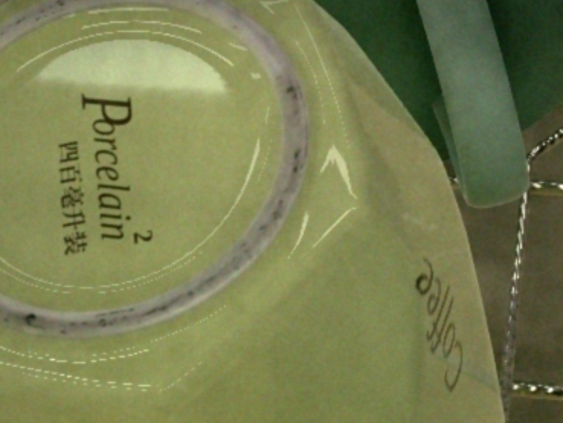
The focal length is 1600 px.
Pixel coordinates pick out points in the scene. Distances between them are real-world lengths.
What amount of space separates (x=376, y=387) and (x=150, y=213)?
3.3 cm

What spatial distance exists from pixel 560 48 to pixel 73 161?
0.137 metres

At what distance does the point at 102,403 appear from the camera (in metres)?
0.170

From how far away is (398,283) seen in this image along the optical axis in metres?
0.183

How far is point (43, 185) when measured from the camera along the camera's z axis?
0.598 ft

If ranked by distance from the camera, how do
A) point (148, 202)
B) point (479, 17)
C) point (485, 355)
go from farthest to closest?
point (479, 17) → point (485, 355) → point (148, 202)

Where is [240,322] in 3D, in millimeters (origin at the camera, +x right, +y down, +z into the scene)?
(-4, 12, 170)

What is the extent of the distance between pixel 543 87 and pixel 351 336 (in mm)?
129

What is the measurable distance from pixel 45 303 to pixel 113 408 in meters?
0.014

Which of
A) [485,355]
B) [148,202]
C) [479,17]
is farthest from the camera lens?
[479,17]

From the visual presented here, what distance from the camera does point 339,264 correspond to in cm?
17.5

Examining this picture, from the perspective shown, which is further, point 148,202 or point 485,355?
point 485,355

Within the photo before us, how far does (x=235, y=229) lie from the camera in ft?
0.574

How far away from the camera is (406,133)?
7.89 inches

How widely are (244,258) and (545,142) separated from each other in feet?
0.472

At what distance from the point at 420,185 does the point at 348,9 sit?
0.090 metres

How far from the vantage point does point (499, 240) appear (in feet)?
1.154

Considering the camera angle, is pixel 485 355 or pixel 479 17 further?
pixel 479 17

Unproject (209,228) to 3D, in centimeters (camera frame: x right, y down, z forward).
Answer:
(-0.8, 0.2, 17.6)

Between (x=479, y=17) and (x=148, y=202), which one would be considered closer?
(x=148, y=202)

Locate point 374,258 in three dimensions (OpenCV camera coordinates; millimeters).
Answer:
(10, 5, 178)

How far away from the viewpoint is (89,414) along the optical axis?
0.172m

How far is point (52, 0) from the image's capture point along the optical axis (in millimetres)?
192
